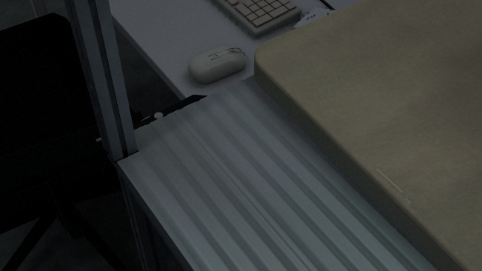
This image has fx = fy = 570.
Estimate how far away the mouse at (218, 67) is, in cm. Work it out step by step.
Real span ~ 5.8 cm
Edges: (211, 50), (223, 79)
Apparent span = sqrt((223 - 211)**2 + (79 - 50)**2) = 31 px
Depth = focal length * real span / apparent span = 570 * 5.8 / 31 = 106.6 cm
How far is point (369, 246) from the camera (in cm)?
72.5
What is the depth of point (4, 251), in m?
1.791
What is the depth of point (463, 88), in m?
0.825
